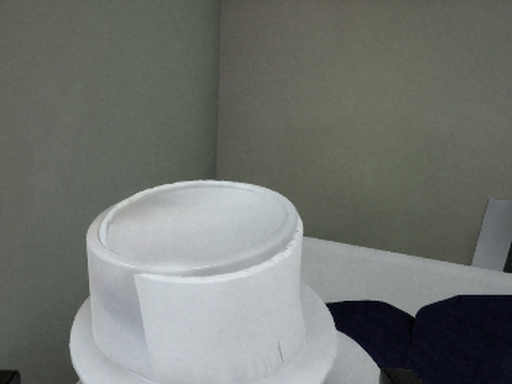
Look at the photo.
(1) What's the spacing between the jaw tips and the surface at <483, 377>? Reply in plain English.
Solution: Approximately 26.6 cm.
